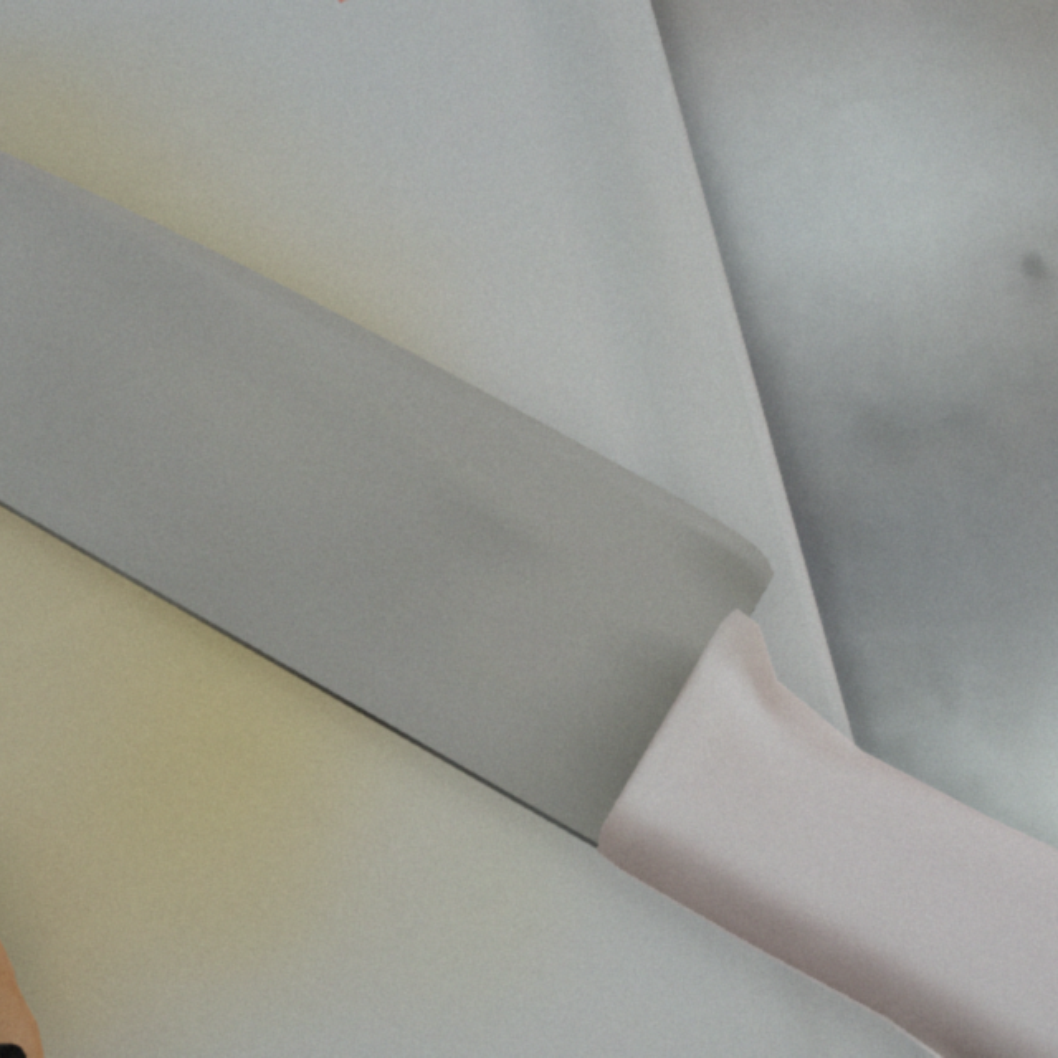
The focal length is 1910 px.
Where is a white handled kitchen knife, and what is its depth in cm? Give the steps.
Pixel: (382, 554)
Edges: (540, 816), (715, 519)
Span in the image = √((715 − 540)² + (816 − 519)²) = 345 px
Actual span ≈ 5.1 cm
Distance from the camera = focal length × actual span ÷ span in the image = 1910 × 5.1 ÷ 345 = 28.2 cm
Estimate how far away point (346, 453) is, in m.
0.274
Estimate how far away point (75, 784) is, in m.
0.256
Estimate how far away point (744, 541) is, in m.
0.278
